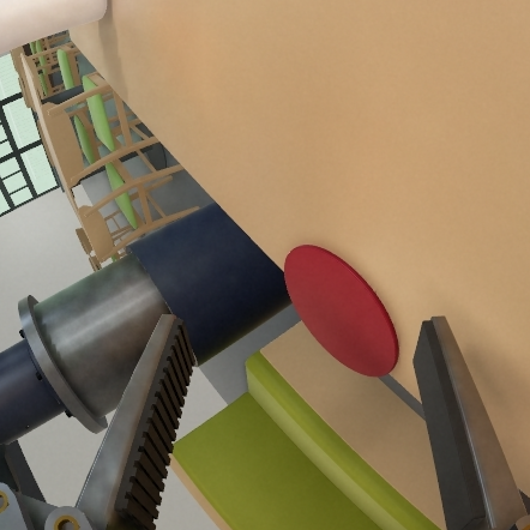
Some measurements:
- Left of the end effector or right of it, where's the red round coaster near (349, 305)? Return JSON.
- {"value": "right"}
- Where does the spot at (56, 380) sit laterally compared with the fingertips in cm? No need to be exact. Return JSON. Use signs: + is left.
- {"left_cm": 25}
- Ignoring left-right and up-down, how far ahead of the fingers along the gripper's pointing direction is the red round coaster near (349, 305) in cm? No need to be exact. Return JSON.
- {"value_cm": 6}
